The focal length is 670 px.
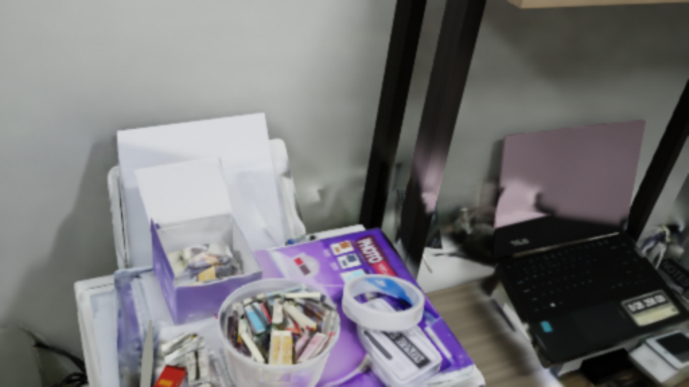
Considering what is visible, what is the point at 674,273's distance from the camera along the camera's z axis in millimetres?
1417

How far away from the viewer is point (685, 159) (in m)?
1.468

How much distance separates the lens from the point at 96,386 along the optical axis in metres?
0.689

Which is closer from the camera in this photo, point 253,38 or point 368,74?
point 253,38

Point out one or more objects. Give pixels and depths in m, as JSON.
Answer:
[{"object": "black laptop", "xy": [552, 204], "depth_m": 1.244}, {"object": "white tape roll", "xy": [408, 293], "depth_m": 0.752}]

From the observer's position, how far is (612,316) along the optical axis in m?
1.195

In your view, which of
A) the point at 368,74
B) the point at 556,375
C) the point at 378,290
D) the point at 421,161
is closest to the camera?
the point at 378,290

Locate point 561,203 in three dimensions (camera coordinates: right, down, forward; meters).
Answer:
(0.407, 0.019, 1.253)

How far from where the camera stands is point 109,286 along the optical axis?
804 millimetres

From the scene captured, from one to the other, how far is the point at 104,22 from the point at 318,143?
1.172ft

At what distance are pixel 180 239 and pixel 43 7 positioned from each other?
0.299 m

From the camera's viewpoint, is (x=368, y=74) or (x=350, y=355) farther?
(x=368, y=74)

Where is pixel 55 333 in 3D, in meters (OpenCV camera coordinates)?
(-0.435, 0.212, 1.009)

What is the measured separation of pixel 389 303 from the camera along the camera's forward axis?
736 millimetres

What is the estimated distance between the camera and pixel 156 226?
2.364 ft

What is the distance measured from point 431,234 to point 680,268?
638 mm

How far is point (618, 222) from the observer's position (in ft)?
4.382

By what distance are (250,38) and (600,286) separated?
0.792 m
